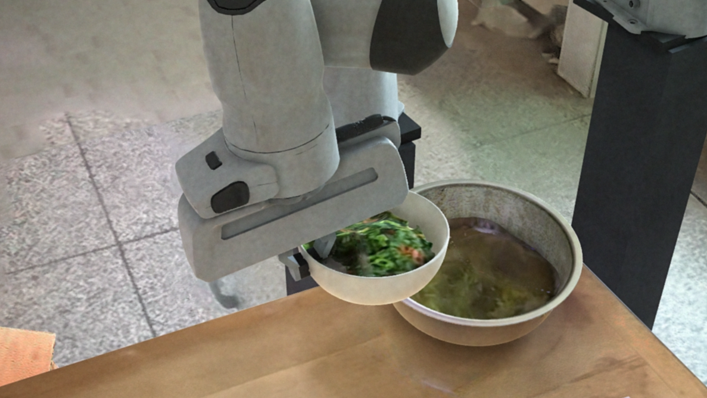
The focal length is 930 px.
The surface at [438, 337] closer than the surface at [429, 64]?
Nope

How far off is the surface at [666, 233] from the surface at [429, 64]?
1154 millimetres

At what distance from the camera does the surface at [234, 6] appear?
644 millimetres

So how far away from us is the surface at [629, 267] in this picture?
1748 millimetres

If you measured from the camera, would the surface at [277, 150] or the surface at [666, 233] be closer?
The surface at [277, 150]

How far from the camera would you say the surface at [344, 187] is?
792 millimetres

